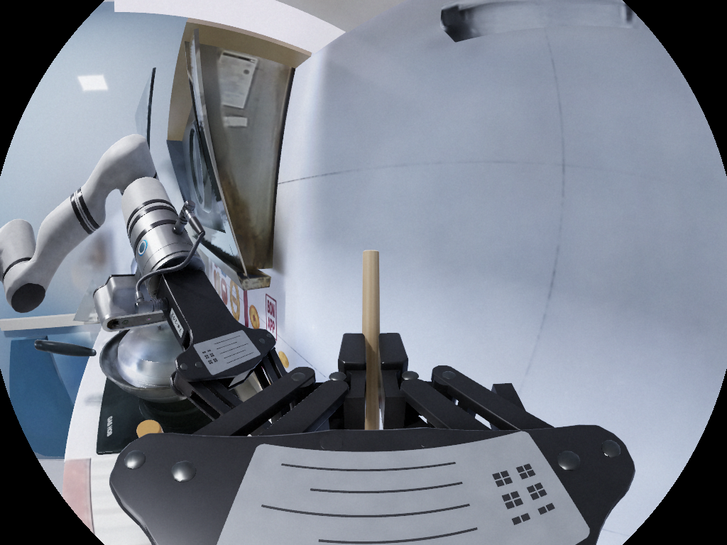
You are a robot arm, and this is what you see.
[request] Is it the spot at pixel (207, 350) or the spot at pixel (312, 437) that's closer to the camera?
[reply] spot at pixel (312, 437)
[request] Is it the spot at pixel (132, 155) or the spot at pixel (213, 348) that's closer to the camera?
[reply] spot at pixel (213, 348)
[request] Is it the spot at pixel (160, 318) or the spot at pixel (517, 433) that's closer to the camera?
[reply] spot at pixel (517, 433)
